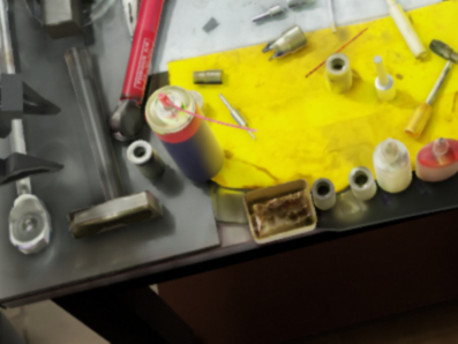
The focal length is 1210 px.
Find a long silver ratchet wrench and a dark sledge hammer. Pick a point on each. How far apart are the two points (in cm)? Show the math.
Long silver ratchet wrench: pixel (28, 227), depth ≈ 144.8 cm
Dark sledge hammer: pixel (88, 98), depth ≈ 151.1 cm
Offset in the image plane ≈ 16.3 cm
Depth offset = 151.1 − 144.8 = 6.3 cm
Distance = √(offset in the image plane² + depth offset²) = √(16.3² + 6.3²) = 17.5 cm
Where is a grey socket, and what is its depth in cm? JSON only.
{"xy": [322, 196], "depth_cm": 139.6}
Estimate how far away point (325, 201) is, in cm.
140.5
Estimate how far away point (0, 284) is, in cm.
145.6
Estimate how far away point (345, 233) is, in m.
1.581
